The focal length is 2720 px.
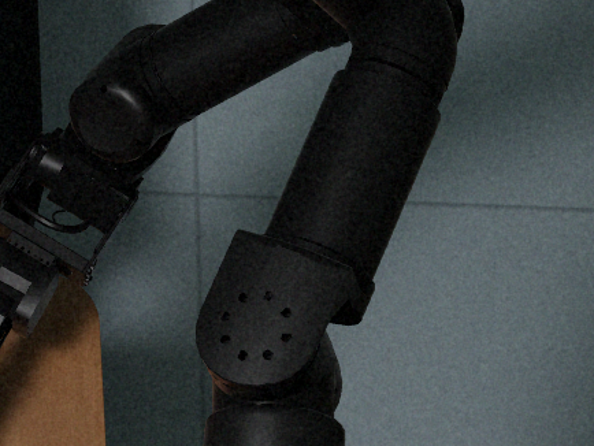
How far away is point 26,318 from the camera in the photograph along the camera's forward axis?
2.17 metres

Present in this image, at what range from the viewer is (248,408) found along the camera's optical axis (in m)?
1.88

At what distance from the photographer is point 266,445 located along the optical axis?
186.5 centimetres

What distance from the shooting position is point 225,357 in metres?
1.86

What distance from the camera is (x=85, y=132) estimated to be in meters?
2.15

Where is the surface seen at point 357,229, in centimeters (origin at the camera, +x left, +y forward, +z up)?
(-4.3, 192.9, -0.4)

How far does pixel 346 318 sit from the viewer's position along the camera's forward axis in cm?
195.5

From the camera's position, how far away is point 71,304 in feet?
7.81

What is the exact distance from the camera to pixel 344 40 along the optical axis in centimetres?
209.7

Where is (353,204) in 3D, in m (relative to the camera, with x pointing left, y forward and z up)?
(-0.040, 1.931, 0.013)

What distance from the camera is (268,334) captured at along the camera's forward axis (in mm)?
1861

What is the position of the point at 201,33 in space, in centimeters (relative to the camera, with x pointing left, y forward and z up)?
(7.4, 211.4, 14.7)
